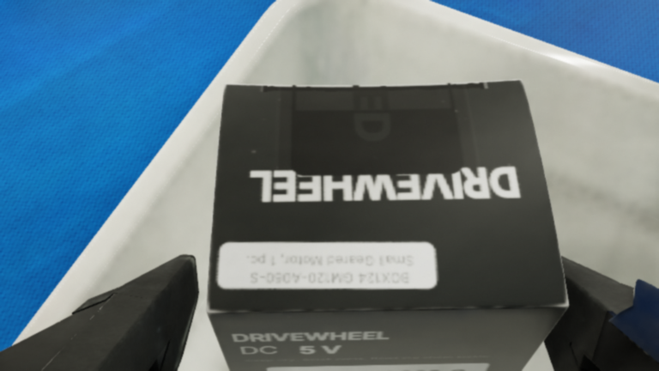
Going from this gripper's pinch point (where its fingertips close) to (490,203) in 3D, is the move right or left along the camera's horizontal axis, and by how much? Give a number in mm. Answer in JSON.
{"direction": "right", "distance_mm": 20}

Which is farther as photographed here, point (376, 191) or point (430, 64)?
point (430, 64)

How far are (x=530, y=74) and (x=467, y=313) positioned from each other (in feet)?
0.463

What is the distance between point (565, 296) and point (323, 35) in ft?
0.532

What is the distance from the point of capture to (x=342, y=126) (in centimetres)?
13.1

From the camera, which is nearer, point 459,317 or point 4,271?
point 459,317

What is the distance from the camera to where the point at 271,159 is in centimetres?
12.7

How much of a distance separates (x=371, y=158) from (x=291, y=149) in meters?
0.014

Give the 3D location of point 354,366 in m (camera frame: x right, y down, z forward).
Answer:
(0.005, 0.035, 0.137)

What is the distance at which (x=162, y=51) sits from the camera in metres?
0.290

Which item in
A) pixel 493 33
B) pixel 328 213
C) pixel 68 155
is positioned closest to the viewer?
pixel 328 213

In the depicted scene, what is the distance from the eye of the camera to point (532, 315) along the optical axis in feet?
0.382

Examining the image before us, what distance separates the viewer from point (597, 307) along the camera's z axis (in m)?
0.120

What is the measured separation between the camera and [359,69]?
0.264 metres

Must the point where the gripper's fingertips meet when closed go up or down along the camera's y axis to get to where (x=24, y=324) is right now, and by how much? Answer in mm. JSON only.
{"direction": "down", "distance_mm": 25}

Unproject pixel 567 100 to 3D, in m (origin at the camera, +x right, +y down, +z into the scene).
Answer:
(0.079, -0.028, 0.236)

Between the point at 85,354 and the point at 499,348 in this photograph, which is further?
the point at 499,348

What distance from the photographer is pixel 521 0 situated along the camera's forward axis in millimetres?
304

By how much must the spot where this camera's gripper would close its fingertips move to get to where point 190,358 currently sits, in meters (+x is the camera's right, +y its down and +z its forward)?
(-0.051, 0.034, 0.071)

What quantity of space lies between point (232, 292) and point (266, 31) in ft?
0.465

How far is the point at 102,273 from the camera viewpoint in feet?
0.640

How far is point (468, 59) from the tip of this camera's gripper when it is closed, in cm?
11.8

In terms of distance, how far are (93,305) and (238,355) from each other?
28mm

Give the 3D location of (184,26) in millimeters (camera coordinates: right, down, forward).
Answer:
(-60, -66, 297)

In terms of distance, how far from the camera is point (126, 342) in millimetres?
109

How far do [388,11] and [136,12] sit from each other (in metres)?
0.116

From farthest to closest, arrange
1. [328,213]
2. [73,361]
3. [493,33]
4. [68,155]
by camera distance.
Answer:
1. [68,155]
2. [493,33]
3. [328,213]
4. [73,361]
